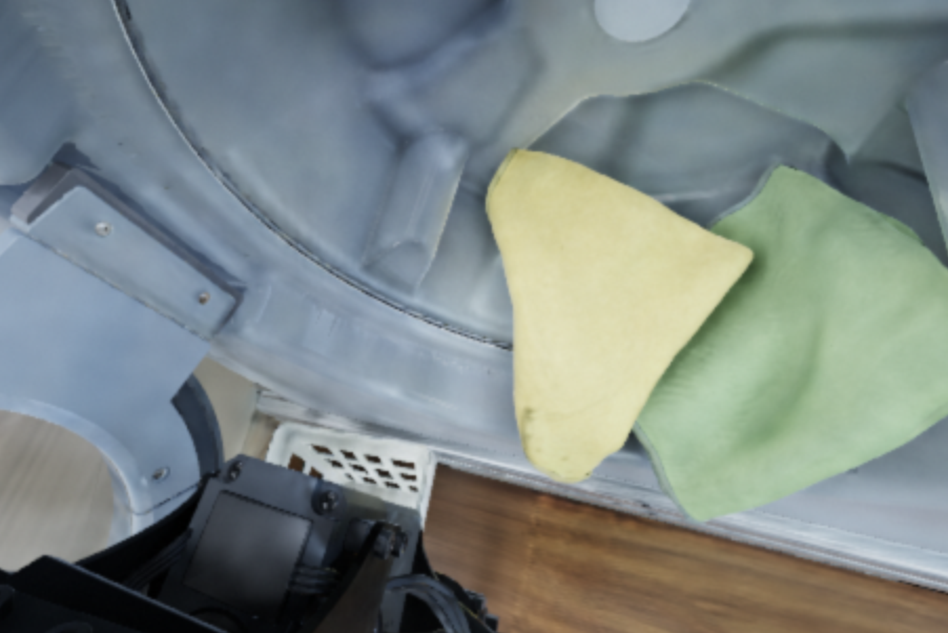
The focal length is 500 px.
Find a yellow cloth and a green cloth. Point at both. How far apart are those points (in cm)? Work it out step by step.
Yellow cloth: pixel (583, 293), depth ~ 19.1 cm
Green cloth: pixel (808, 379), depth ~ 15.7 cm
Gap in the image plane ~ 6.6 cm
Depth gap = 19.1 - 15.7 = 3.4 cm
Total distance = sqrt(gap in the image plane**2 + depth gap**2) = sqrt(6.6**2 + 3.4**2) = 7.4 cm
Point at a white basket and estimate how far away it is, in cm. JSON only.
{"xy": [280, 446], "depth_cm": 29.3}
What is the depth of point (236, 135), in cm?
15.7
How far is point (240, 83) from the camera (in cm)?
15.4
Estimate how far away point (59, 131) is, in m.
0.119
